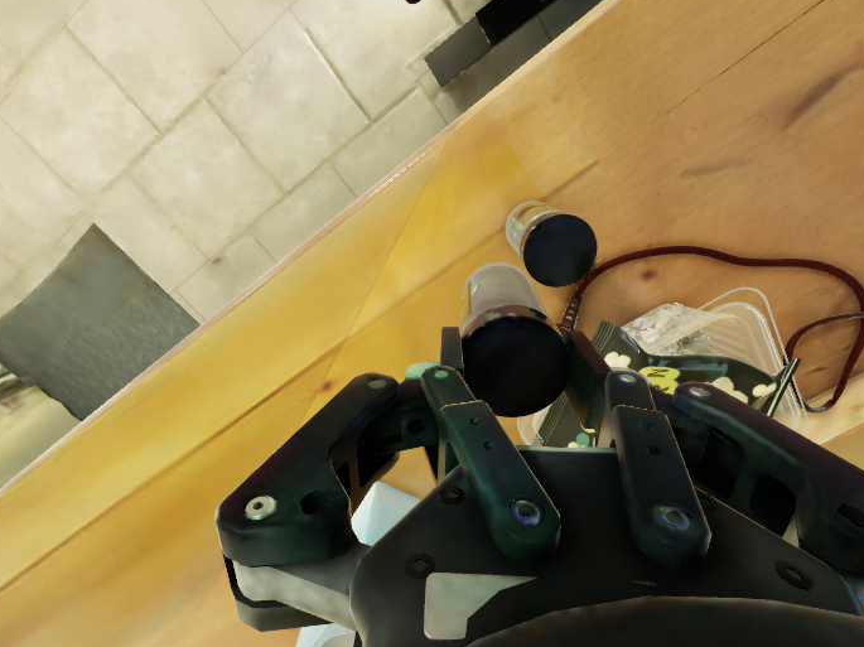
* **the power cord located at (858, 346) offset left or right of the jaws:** 33.5cm to the right
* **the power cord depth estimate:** 36.5cm
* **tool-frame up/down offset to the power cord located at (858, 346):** 8.2cm down
